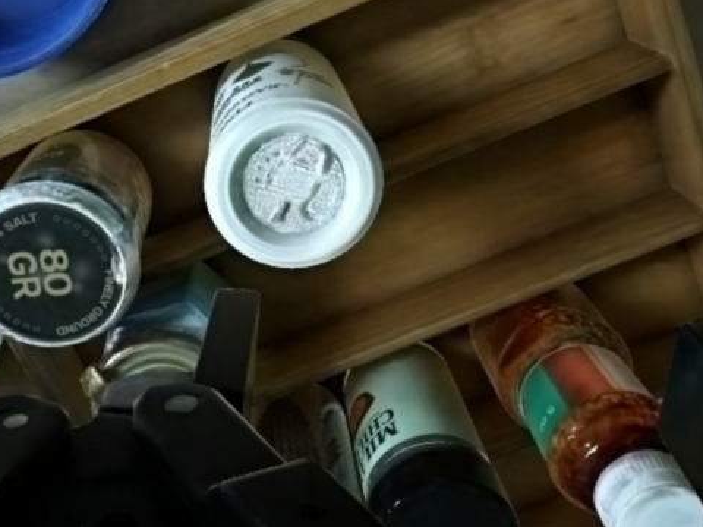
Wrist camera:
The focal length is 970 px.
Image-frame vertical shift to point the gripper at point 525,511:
Down
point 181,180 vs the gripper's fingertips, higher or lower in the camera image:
Higher
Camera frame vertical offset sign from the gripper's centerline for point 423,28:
Up
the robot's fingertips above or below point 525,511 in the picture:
Above
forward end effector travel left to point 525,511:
22.2 centimeters
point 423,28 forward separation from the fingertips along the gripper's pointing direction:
21.7 centimeters
